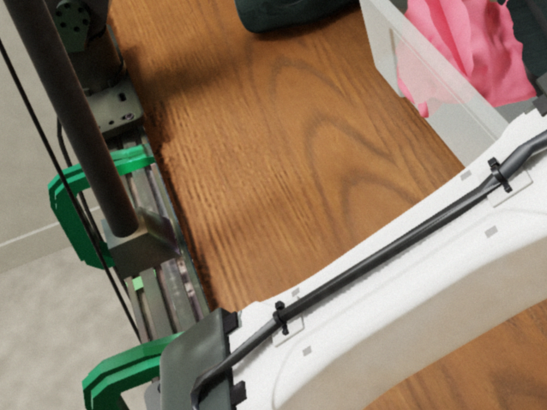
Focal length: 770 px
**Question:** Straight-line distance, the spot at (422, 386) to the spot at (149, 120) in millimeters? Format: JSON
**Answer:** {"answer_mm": 422}

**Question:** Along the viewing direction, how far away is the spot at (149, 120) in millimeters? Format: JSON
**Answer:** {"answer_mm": 843}

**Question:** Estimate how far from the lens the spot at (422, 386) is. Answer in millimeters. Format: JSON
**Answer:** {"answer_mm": 578}

